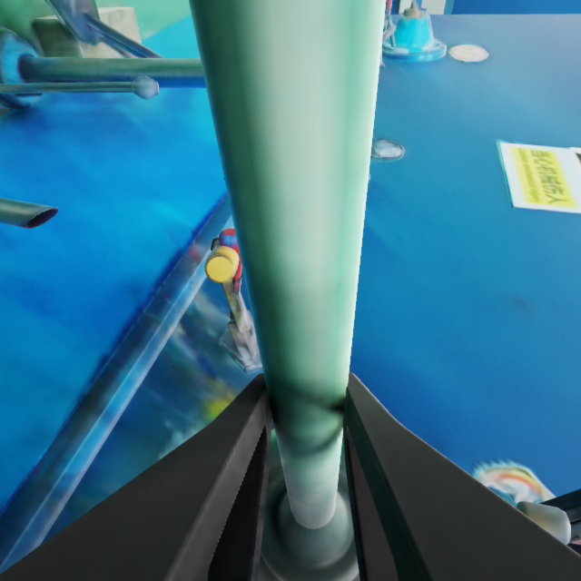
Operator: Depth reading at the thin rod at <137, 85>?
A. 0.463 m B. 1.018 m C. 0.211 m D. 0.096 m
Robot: A
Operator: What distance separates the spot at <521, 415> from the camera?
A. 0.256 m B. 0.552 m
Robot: A
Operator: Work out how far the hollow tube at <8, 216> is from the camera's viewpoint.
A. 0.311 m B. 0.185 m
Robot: A
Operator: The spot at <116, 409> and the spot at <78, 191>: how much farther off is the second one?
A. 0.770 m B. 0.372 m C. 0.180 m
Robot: C
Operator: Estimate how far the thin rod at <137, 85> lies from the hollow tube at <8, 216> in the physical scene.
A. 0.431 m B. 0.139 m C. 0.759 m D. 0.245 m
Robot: D
